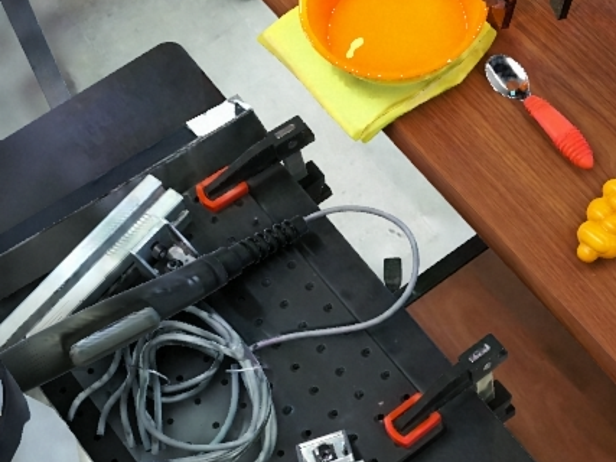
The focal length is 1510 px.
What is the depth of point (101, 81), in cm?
135.3
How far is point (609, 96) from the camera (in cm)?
128.1
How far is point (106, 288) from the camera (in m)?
1.195
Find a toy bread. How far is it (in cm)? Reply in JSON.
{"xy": [599, 228], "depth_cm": 118.6}
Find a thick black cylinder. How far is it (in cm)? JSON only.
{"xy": [69, 341], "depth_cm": 111.6}
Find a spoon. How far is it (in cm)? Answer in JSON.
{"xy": [504, 65], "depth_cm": 129.7}
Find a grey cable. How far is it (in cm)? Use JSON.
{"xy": [263, 425], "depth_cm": 113.4}
